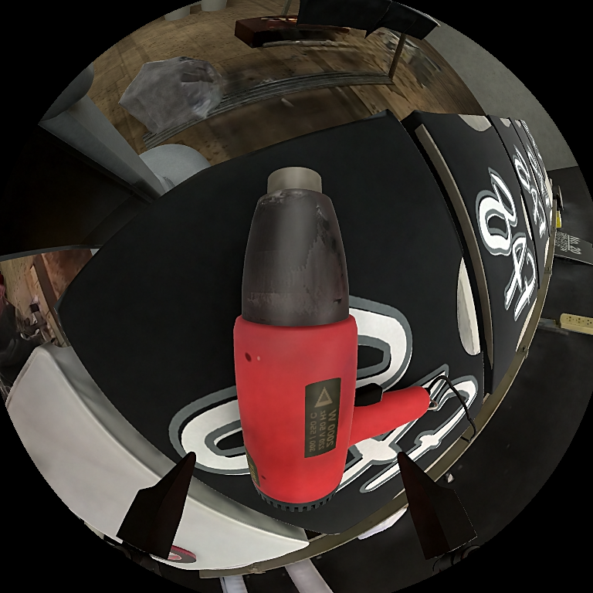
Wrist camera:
Compared with point column 105, row 149, is the red heat gun @ column 296, row 234 closer to the camera? -> Yep.
How far is point column 239, row 294 from me, looking through this camera, in mm? Number only. -> 150
Estimate the true distance between point column 105, row 149 and the red heat gun @ column 296, row 234. Use mm. Number only. -> 256
